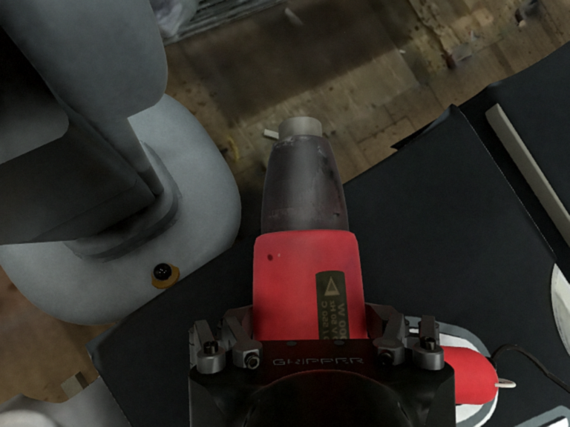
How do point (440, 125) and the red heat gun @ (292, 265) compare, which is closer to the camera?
The red heat gun @ (292, 265).
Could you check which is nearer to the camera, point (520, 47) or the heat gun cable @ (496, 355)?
The heat gun cable @ (496, 355).
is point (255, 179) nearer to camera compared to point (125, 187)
No.
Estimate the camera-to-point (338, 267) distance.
About 184 millimeters.
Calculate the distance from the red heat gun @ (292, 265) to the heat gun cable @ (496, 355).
About 209 millimeters.
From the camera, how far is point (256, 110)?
About 1134 millimeters.
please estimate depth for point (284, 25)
About 1217 millimeters.
